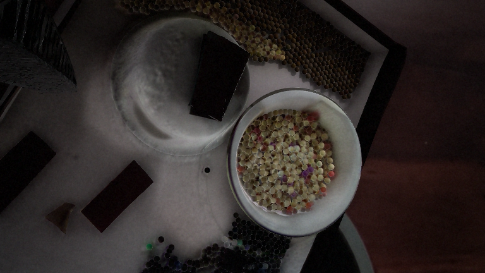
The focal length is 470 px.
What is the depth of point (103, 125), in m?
0.334
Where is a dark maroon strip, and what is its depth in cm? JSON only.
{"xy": [39, 153], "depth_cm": 31.4}
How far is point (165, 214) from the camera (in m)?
0.350
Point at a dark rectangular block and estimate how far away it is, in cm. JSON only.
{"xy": [215, 60], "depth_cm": 31.9}
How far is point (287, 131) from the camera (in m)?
0.367
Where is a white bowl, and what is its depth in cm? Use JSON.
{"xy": [343, 166], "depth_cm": 37.3}
